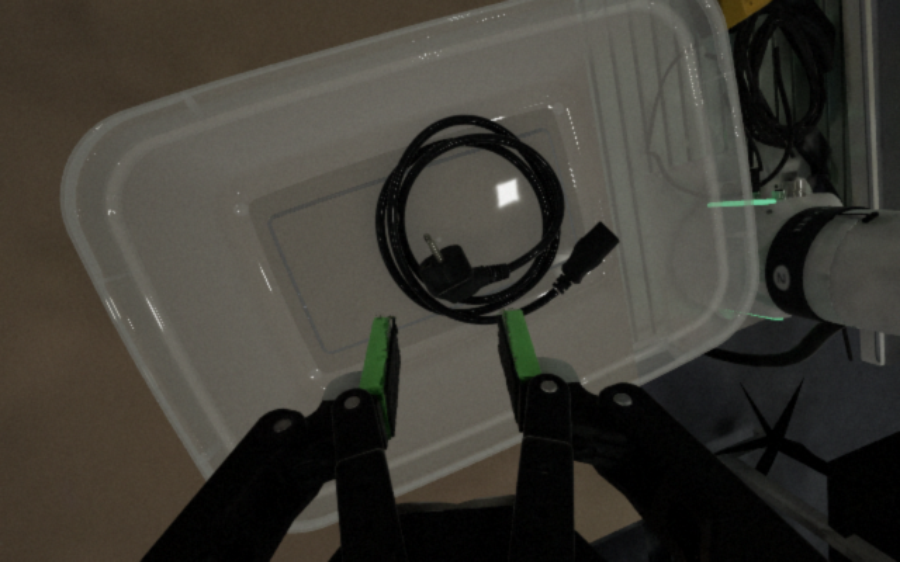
Only counting the approach direction, the black power cable @ column 449, row 283 is forward of the fingertip plane by 120 mm.
Relative to my fingers, the point at column 31, row 441 is on my left.
For the fingers to point right at the point at column 426, row 17, the wrist-cam view says move up.
The point at column 31, row 441 lies ahead of the gripper tips, along the gripper axis, by 66 mm.
The lateral correction needed for the point at column 530, row 284 is to the right.
